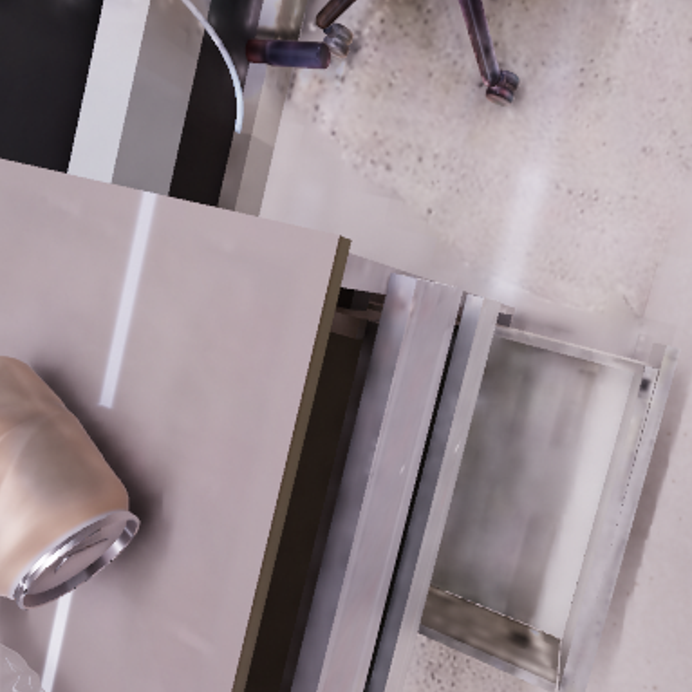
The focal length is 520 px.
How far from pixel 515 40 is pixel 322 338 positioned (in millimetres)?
1056

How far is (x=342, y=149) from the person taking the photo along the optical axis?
1.20 m

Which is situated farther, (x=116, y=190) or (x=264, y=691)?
(x=264, y=691)

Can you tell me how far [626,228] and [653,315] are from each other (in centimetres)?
17.8

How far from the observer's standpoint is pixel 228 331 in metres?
0.28

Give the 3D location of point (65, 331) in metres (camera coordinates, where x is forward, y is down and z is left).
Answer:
(0.323, -0.010, 0.152)

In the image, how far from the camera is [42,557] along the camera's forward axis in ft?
0.82

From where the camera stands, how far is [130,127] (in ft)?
3.04

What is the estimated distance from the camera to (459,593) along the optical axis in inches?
37.27

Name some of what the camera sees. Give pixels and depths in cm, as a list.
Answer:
- orange can [13, 441]: 26.8 cm

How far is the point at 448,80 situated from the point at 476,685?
129.4cm

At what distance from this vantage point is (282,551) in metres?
0.54

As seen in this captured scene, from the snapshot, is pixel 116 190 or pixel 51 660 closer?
pixel 116 190

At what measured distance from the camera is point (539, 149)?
3.310 ft

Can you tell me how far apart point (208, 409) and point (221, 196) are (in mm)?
1045

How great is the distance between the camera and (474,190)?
1071 mm

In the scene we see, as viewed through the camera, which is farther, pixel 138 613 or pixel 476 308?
pixel 476 308

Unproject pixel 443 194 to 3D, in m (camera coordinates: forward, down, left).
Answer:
(1.101, -0.333, -0.218)
